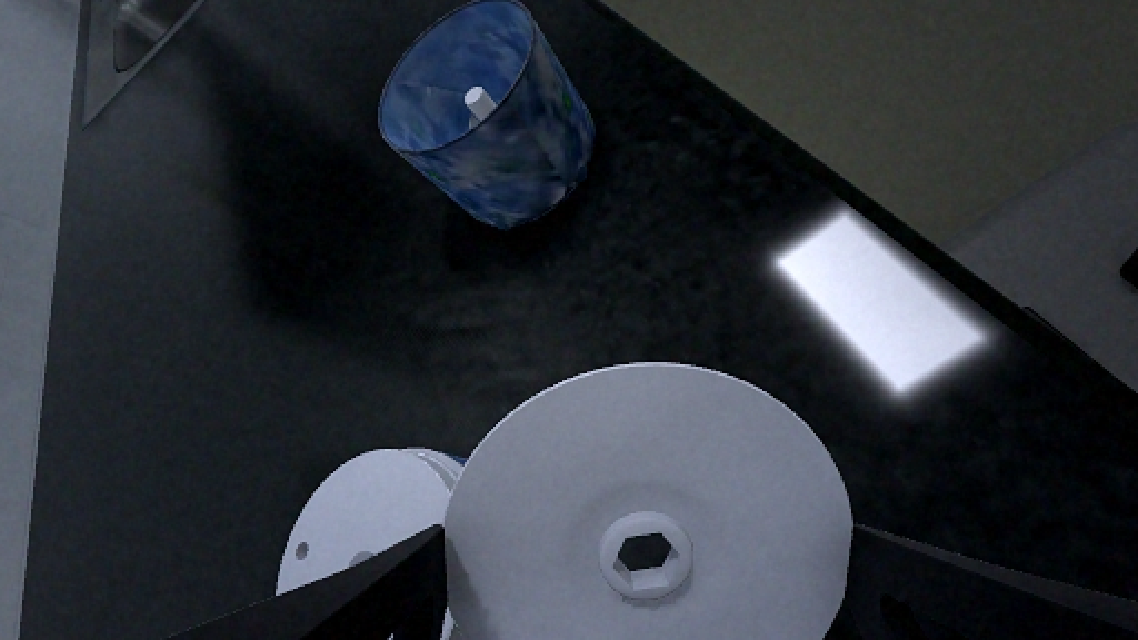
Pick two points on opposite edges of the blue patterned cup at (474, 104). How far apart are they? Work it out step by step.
Actual size ~ 10.9 cm
Edge pixels: (428, 28), (540, 215)
Apparent size = sqrt((540 - 428)**2 + (215 - 28)**2) = 218 px
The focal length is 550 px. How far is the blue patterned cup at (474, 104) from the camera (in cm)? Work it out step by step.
Depth = focal length * actual size / apparent size = 550 * 10.9 / 218 = 27.5 cm
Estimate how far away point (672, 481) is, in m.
0.111
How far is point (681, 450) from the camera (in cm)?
10.8
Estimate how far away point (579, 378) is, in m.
0.104
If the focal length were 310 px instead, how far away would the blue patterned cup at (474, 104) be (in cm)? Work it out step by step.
Depth = focal length * actual size / apparent size = 310 * 10.9 / 218 = 15.5 cm
